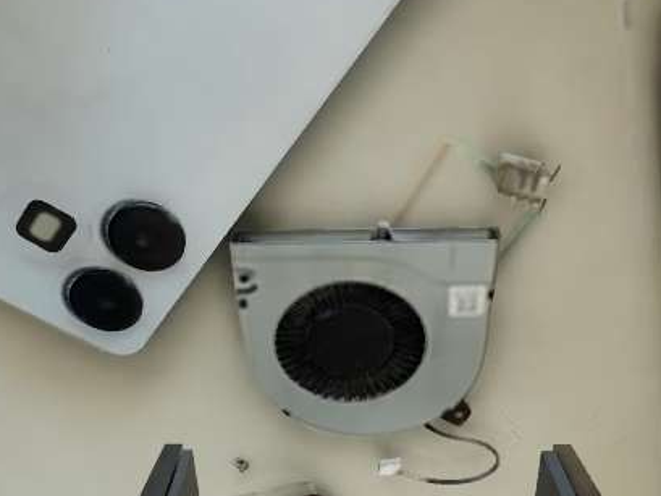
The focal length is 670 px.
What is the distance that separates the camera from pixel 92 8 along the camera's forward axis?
143mm

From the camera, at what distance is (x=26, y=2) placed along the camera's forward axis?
0.468ft

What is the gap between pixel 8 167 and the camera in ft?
0.530

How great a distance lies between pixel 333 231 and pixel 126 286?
56 millimetres

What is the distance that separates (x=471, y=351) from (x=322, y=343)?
0.043 meters

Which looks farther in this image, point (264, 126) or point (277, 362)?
point (277, 362)

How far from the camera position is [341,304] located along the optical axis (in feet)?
0.607

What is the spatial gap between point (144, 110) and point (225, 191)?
0.026 meters

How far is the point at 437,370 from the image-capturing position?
195 millimetres

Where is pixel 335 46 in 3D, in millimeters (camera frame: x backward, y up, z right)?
(-146, 44, 1)

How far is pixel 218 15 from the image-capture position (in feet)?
0.470

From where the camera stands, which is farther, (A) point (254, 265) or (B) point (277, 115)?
(A) point (254, 265)

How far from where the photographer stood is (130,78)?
15.0 cm

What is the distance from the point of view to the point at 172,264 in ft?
0.568

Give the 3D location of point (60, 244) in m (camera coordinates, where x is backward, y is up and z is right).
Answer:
(-0.172, 0.001, -0.069)

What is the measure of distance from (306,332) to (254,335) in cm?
1.5

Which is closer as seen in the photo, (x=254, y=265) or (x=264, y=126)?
(x=264, y=126)
